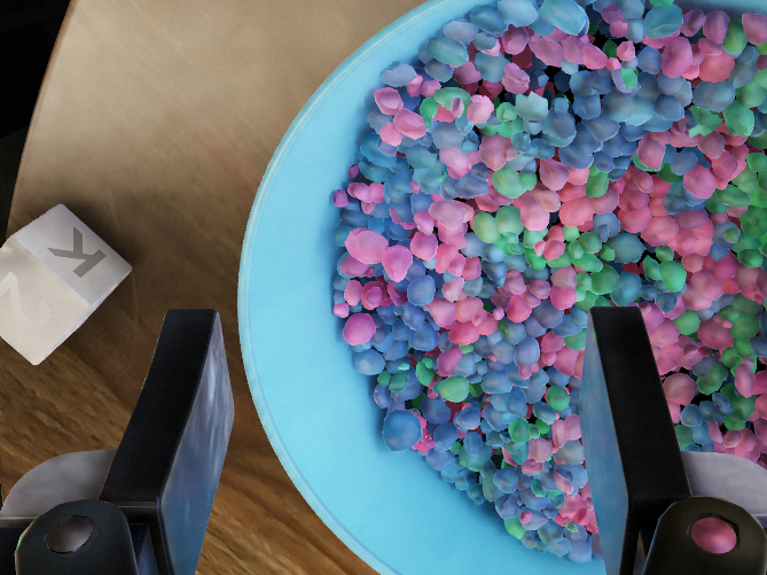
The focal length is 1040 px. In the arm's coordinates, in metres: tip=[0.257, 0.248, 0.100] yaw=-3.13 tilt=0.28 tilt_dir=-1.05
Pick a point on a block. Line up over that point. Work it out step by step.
Block: pixel (62, 278)
Spot straight below the gripper: (477, 157)
Gap right in the image ≈ -0.119 m
Gap up in the image ≈ -0.045 m
Image right, in the arm's axes = (cos(yaw), sin(yaw)) = (cos(-3.13), sin(-3.13)) = (-1.000, -0.012)
Image up, in the arm's axes = (-sin(yaw), cos(yaw)) = (0.012, -1.000)
Move = gap right × image right + gap up × image up = -0.119 × (-1.000, -0.012) + (-0.045) × (0.012, -1.000) = (0.118, 0.046) m
Goal = tip + move = (0.257, 0.248) + (0.118, 0.046) = (0.375, 0.294) m
Distance to move = √(0.118² + 0.046²) = 0.127 m
Lined up before the move (within 0.02 m)? 0.127 ≥ 0.02, so no
